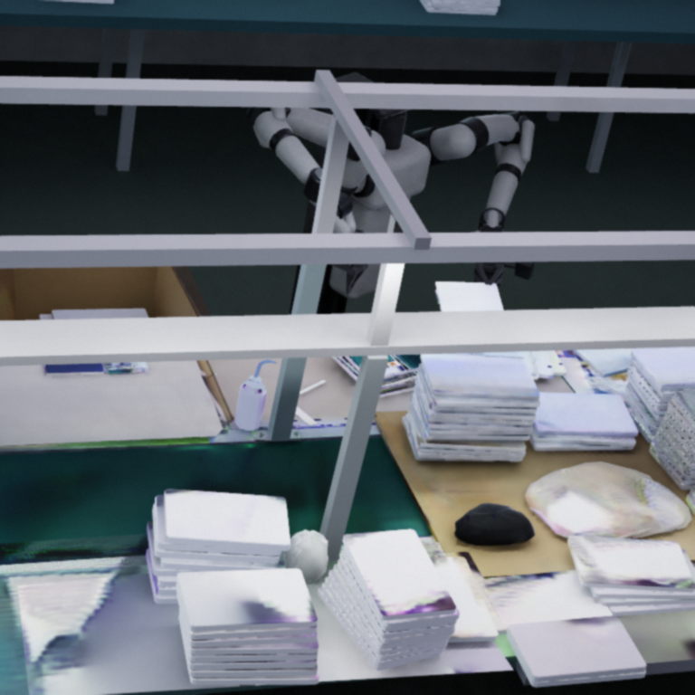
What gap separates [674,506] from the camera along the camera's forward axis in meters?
4.401

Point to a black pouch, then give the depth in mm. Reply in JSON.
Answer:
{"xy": [509, 526], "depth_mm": 4202}

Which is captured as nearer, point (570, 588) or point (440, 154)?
point (570, 588)

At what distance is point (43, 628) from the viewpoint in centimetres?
379.7

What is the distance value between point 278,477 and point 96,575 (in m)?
0.541

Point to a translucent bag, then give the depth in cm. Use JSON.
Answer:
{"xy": [555, 494], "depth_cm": 436.6}

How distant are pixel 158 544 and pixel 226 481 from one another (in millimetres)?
423

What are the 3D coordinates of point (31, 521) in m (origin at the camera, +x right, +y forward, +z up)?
(-0.647, 4.070, -0.356)

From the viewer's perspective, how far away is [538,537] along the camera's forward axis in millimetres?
4267

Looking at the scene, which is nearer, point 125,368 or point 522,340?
point 522,340

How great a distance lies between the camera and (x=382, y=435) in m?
4.505

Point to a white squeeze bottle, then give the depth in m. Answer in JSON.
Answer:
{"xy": [247, 397], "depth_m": 4.396}

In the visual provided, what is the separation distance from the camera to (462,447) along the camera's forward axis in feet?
14.484

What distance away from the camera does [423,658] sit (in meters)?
3.896

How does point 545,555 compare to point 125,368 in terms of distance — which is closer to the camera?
point 545,555

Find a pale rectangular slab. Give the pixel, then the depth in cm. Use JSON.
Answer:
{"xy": [451, 366], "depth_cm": 445.5}

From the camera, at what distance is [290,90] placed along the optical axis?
4.094 metres

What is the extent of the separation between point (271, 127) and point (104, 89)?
25.34 inches

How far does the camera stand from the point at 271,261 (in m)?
3.557

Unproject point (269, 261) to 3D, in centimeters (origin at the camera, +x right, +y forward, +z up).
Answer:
(-14.0, 355.5, 15.3)

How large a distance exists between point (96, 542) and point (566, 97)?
1.376 metres

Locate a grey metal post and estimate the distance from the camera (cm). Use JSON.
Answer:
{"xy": [286, 403], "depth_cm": 437.3}
